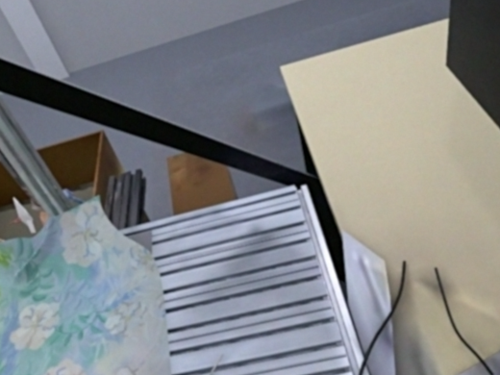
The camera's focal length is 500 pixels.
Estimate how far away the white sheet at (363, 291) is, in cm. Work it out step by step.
Physical size ≈ 6.0 cm
Opposite edges: (348, 293), (388, 290)
Size in the image = √((388 - 348)² + (293 - 290)²) = 40 px
Depth = focal length × physical size / size in the image = 500 × 6.0 / 40 = 75.0 cm
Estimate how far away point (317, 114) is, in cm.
117.1
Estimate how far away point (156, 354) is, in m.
0.785
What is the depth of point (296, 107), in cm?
121.4
